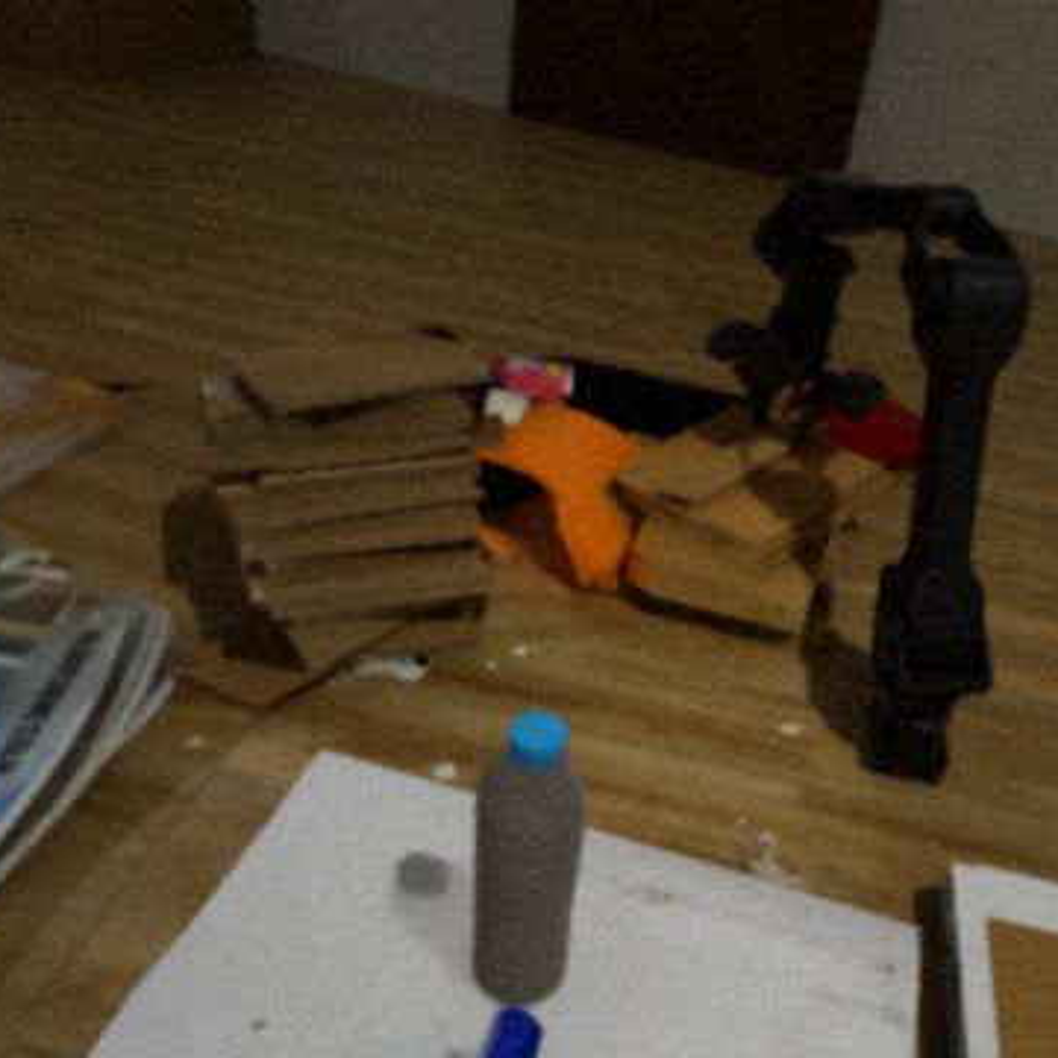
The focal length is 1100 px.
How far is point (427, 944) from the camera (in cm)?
72.9
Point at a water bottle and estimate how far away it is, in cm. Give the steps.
Position in the image: (524, 941)
Opposite edges: (473, 871), (578, 871)
Apparent span = 578 − 473 = 105 px
Real span ≈ 6.1 cm
Depth = focal length × real span ÷ apparent span = 1100 × 6.1 ÷ 105 = 63.9 cm
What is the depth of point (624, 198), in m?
2.204
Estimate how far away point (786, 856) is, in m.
0.837
